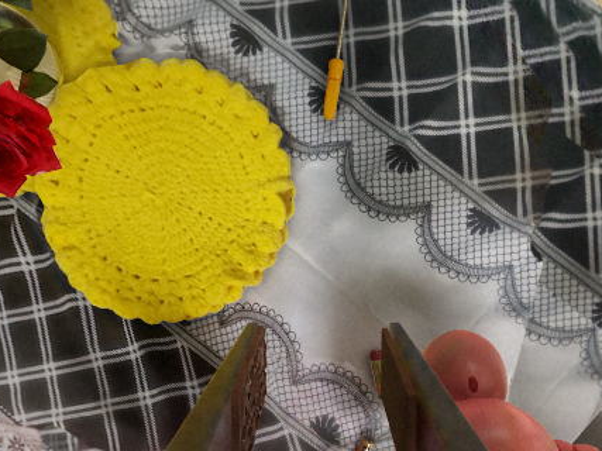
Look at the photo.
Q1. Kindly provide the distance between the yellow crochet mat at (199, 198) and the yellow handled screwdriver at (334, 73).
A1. The direct distance between the yellow crochet mat at (199, 198) and the yellow handled screwdriver at (334, 73) works out to 7.5 inches.

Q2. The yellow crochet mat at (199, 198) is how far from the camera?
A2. The yellow crochet mat at (199, 198) has a depth from the camera of 18.5 inches.

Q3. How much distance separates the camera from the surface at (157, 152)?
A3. The depth of the surface at (157, 152) is 18.5 inches.

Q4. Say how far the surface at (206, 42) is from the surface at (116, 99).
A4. The real-world distance between the surface at (206, 42) and the surface at (116, 99) is approximately 4.4 inches.

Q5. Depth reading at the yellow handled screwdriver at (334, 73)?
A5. The scene depth at the yellow handled screwdriver at (334, 73) is 17.3 inches.

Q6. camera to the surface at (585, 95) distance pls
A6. From where the picture was taken, the surface at (585, 95) is about 16.5 inches away.

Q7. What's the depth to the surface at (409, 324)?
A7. The scene depth at the surface at (409, 324) is 17.7 inches.

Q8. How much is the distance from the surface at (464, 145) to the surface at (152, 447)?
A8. The estimated distance from the surface at (152, 447) to the surface at (464, 145) is 18.4 inches.

